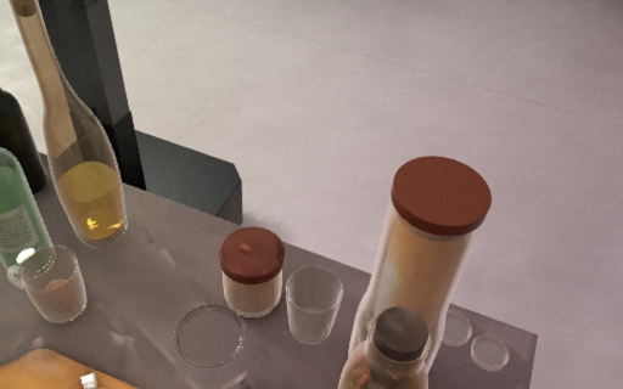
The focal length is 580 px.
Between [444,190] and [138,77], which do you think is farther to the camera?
[138,77]

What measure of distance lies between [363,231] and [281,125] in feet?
2.174

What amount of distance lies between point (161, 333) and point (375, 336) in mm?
388

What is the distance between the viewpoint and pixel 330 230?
2.135 meters

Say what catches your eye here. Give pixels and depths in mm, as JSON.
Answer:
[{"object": "clear measuring cup", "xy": [62, 261], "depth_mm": 829}, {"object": "clear glass dish", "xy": [212, 323], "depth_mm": 835}, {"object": "long clear bottle", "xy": [71, 141], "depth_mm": 767}, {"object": "small clear tumbler", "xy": [308, 323], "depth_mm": 776}]

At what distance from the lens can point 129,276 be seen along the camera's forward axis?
2.915 ft

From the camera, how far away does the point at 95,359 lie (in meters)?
0.793

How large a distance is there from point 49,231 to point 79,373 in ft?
0.899

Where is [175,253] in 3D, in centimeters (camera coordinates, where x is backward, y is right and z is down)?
(-92.4, -21.4, 9.3)

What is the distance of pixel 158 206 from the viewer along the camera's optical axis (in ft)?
3.251

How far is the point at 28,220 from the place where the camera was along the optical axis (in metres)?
0.802

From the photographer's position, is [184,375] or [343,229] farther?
[343,229]

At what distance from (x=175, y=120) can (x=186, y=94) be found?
0.193m

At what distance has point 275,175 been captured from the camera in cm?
231.4

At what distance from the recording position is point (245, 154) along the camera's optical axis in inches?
93.96

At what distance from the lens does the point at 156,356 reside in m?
0.801

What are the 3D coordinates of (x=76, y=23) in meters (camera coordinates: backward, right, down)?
(-1.367, -0.550, -0.400)

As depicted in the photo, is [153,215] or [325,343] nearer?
[325,343]
